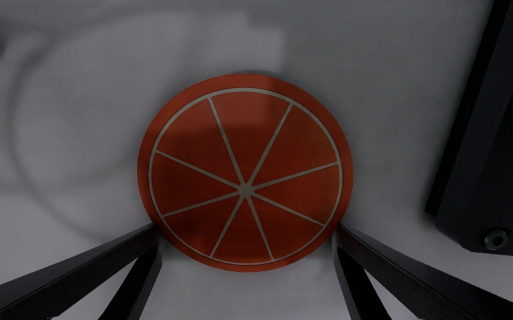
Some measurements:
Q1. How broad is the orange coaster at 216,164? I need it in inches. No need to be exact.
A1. 4 inches

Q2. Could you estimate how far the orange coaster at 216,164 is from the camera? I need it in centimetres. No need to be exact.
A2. 8 centimetres

